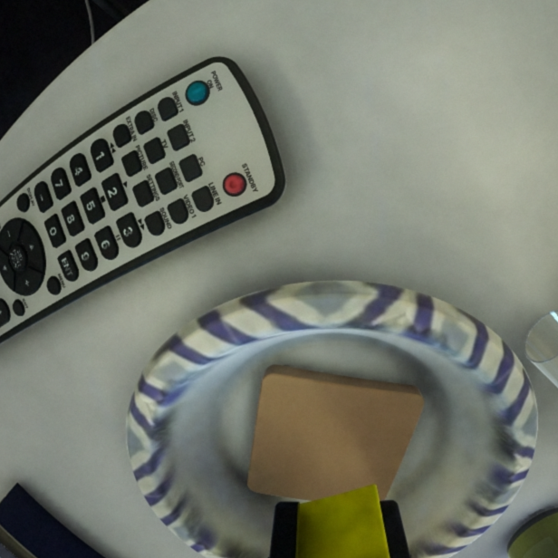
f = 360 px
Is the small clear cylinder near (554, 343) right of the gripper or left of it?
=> right
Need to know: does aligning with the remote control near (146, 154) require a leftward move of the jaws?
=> yes
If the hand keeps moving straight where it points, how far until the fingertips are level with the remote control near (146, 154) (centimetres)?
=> approximately 2.8 centimetres
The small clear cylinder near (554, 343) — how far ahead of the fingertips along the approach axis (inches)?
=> approximately 1.9 inches
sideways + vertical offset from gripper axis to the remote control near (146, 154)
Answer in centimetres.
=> 5.7 centimetres to the left and 10.7 centimetres up
